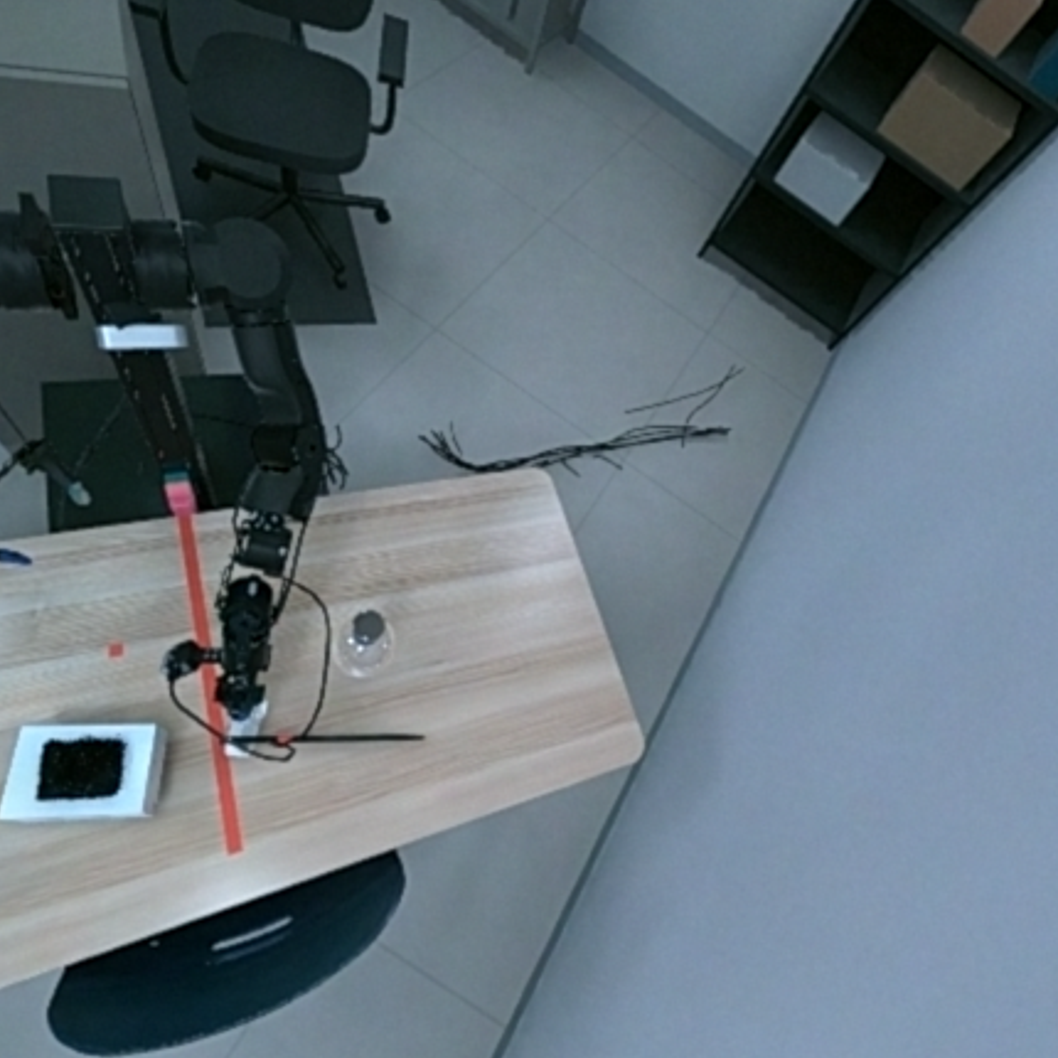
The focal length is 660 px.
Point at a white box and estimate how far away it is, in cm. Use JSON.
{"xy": [23, 776], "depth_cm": 83.2}
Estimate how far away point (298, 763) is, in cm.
100.3
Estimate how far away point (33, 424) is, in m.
1.64
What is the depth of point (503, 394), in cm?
228.2
